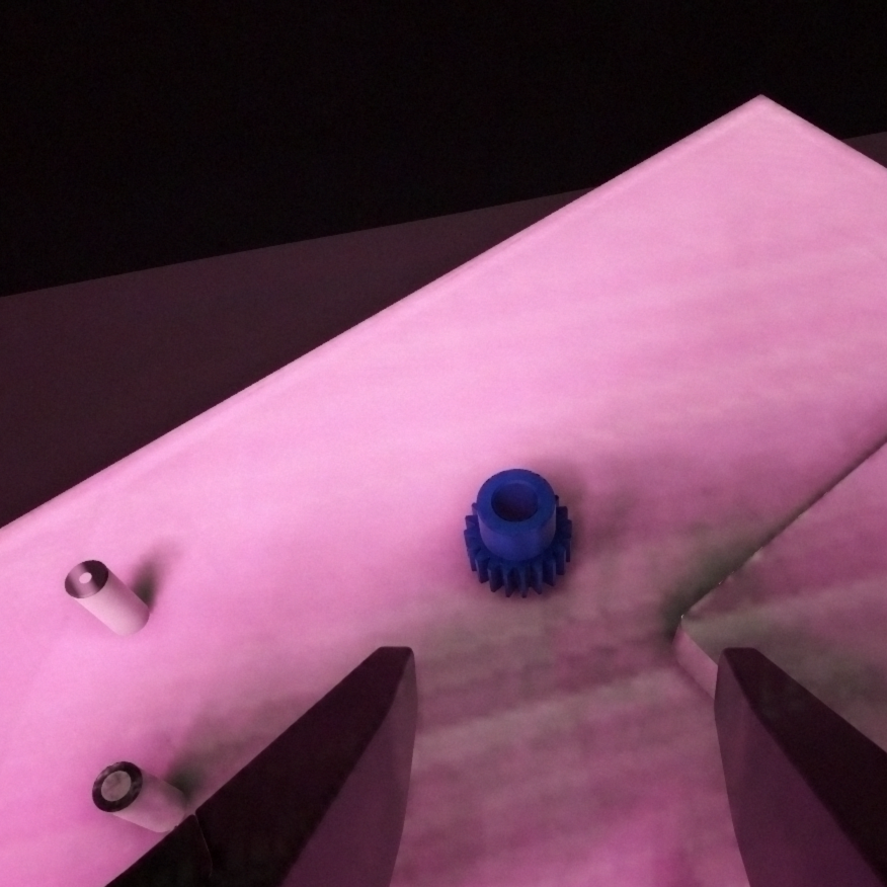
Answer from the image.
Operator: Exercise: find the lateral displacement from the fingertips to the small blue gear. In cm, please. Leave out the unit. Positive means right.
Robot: -0.8
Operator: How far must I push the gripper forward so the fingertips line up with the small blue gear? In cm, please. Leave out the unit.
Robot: 5.3
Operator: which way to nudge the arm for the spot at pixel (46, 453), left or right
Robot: left
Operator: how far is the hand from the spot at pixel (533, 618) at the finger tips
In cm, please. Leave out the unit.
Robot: 6.2
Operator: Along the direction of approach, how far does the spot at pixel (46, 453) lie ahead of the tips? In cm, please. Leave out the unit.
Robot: 9.8
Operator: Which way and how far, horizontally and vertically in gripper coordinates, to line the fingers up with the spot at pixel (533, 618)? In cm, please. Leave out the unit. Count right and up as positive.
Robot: [-0.5, -2.7]
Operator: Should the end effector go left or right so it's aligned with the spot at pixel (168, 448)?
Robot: left
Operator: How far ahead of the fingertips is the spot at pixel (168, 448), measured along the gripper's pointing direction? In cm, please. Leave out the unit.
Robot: 9.1
